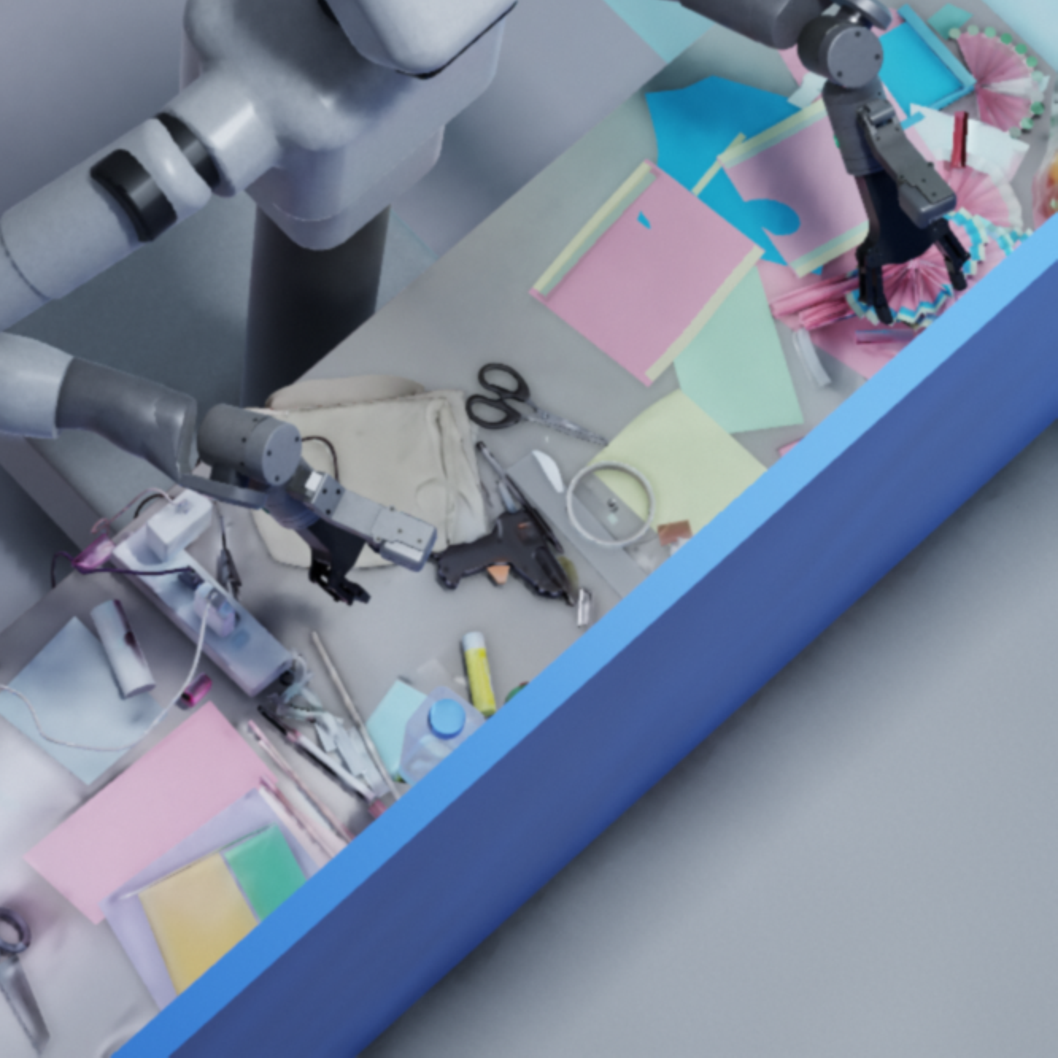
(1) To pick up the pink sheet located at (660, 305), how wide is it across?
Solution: Just about 16 cm.
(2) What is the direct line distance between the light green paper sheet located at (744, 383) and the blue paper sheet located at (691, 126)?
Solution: My estimate is 28 cm.
